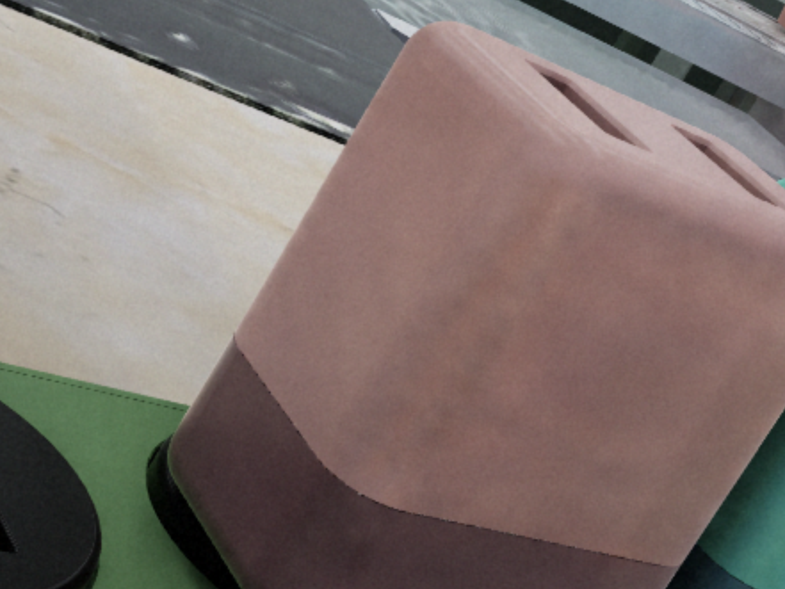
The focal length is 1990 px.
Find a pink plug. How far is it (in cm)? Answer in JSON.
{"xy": [438, 443], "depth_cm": 15.1}
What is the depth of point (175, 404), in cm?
19.0
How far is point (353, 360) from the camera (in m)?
0.153
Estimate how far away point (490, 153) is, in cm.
14.8
